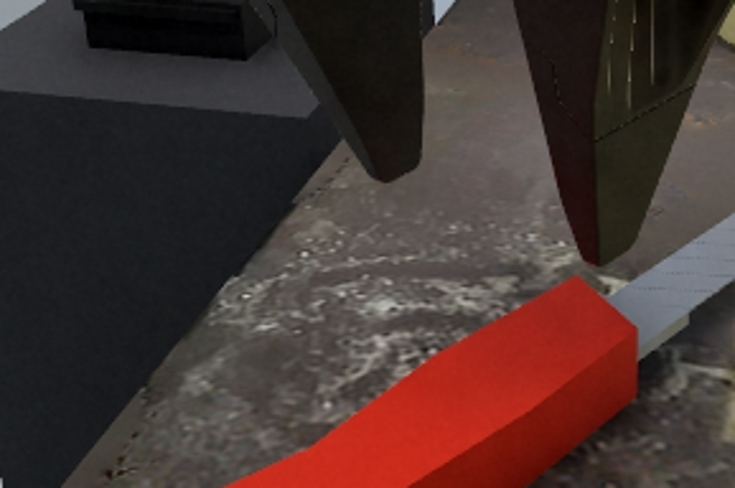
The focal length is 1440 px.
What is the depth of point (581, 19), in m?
0.20
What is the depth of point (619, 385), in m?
0.31
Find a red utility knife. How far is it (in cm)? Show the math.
Position in the image: (532, 377)
Opposite edges: (484, 328), (561, 457)
Size in pixels = √((561 − 484)² + (457 − 328)²) = 150 px
Real size ≈ 3.2 cm
Distance from the camera = focal length × real size / size in pixels = 1440 × 3.2 / 150 = 30.7 cm
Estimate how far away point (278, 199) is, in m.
0.48
